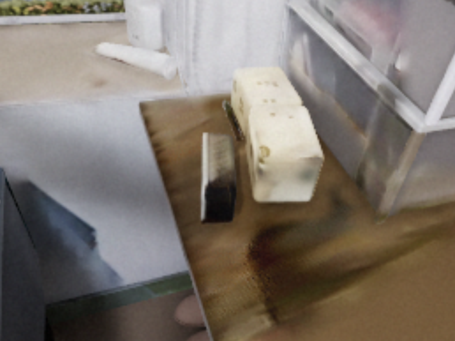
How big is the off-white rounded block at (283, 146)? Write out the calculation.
Actual size ≈ 15.0 cm
Opposite edges: (282, 106), (286, 201)
Size in the image = √((286 - 282)² + (201 - 106)²) = 95 px
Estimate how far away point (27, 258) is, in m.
0.836
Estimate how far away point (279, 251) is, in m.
0.594
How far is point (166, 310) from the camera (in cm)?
125.6
